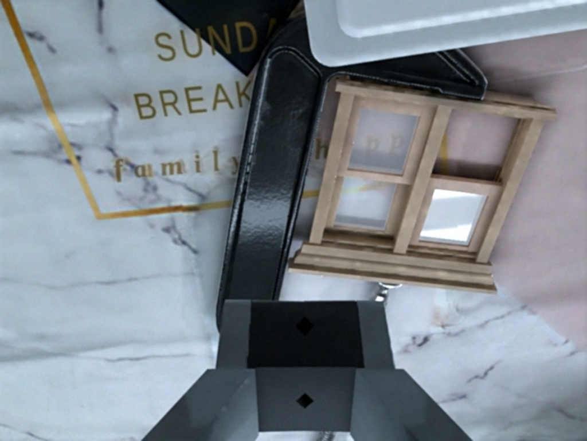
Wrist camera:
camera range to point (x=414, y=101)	394 millimetres
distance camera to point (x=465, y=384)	567 millimetres
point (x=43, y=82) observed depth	402 millimetres
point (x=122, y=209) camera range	457 millimetres
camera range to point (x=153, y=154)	432 millimetres
